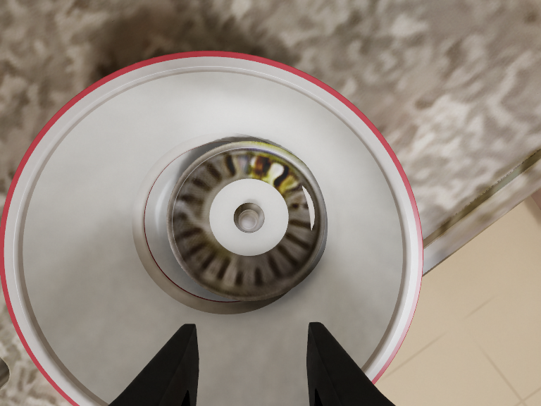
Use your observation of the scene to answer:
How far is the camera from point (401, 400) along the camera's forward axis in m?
1.16

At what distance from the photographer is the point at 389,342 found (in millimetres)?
167

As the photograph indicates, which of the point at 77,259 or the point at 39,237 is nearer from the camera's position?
the point at 39,237

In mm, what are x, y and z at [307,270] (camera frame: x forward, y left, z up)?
(227, -19, -35)

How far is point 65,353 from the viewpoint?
0.17 m

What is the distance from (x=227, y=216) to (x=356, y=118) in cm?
10.6

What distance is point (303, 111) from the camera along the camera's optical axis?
17.0cm

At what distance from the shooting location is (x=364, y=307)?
18.8 centimetres

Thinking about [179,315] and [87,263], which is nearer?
[87,263]

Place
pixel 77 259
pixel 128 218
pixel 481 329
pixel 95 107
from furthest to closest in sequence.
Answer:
pixel 481 329, pixel 128 218, pixel 77 259, pixel 95 107

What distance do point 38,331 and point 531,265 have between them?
3.947 ft

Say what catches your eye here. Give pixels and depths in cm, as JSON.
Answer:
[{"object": "sink strainer", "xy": [189, 192], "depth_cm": 22.3}]

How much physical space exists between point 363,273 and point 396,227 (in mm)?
37

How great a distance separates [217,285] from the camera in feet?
0.75

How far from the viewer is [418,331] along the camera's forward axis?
3.677ft

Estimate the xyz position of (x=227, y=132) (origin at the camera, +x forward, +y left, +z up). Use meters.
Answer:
(0.217, 0.021, 0.035)

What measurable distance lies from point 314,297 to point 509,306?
3.601 ft

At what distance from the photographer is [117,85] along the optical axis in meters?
0.15
